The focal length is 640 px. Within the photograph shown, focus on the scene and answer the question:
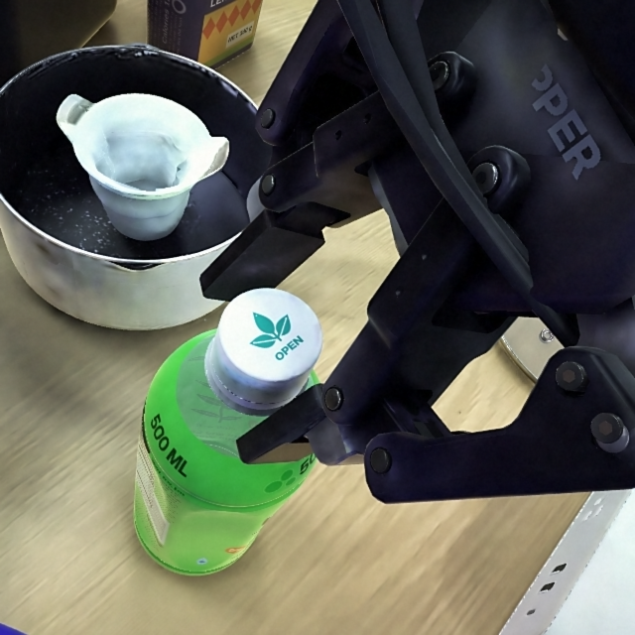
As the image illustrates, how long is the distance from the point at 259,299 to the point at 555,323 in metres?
0.088

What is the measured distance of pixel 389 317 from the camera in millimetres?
129

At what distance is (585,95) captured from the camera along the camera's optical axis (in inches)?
4.30

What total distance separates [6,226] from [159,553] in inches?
7.43

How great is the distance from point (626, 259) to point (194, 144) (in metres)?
0.318

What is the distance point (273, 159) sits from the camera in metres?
0.179

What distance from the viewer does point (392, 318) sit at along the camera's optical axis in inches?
5.04

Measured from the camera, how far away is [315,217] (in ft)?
0.581

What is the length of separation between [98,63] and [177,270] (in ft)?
0.523

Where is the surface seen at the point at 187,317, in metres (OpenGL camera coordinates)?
(-0.079, 0.000, -0.389)

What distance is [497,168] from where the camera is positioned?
0.370 ft

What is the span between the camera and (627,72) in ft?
0.280

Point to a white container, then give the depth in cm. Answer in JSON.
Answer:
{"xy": [156, 181], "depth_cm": 41.5}

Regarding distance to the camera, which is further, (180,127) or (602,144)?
(180,127)

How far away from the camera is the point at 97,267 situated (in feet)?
1.074

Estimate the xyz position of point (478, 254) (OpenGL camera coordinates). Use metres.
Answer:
(0.030, 0.012, -0.121)

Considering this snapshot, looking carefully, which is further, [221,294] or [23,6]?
[23,6]
